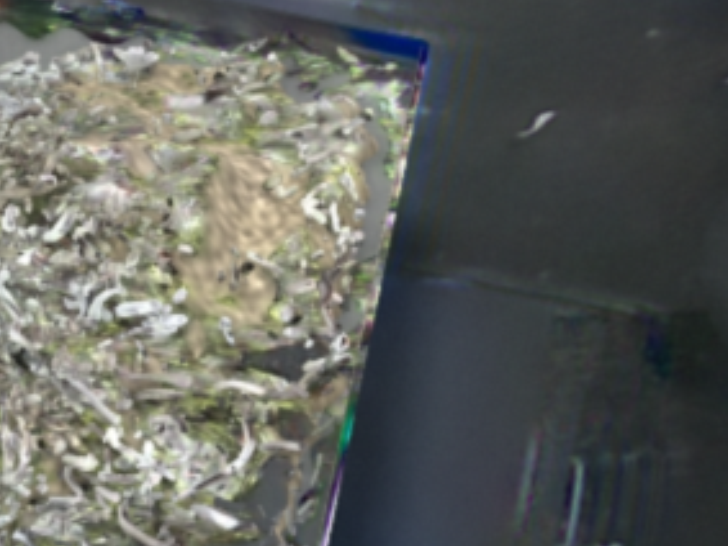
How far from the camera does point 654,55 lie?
3407mm

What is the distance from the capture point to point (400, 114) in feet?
8.30

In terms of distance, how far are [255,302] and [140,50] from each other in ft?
1.36

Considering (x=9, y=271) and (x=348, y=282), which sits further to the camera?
(x=348, y=282)

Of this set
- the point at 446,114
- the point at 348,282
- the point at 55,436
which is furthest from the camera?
the point at 446,114

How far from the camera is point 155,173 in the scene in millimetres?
2205

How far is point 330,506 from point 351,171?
51.9 centimetres

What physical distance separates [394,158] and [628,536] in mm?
688

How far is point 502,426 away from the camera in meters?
2.87

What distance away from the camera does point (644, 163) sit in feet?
10.60

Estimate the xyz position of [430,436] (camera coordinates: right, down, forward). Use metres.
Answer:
(0.100, 0.244, 2.852)

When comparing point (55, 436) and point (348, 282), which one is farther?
point (348, 282)

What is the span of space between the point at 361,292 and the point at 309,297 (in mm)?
93

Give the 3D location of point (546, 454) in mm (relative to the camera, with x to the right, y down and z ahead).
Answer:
(272, 271, 2836)

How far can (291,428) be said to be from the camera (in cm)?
214.1

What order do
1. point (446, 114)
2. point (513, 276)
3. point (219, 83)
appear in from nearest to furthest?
point (219, 83), point (513, 276), point (446, 114)

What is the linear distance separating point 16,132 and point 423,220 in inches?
41.77

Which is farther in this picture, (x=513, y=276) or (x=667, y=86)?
(x=667, y=86)

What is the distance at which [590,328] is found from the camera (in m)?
2.99

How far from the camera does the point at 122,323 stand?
2.15m

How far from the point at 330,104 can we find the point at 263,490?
59.3 centimetres

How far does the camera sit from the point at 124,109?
2.37m

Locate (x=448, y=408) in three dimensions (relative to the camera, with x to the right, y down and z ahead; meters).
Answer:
(0.128, 0.204, 2.886)
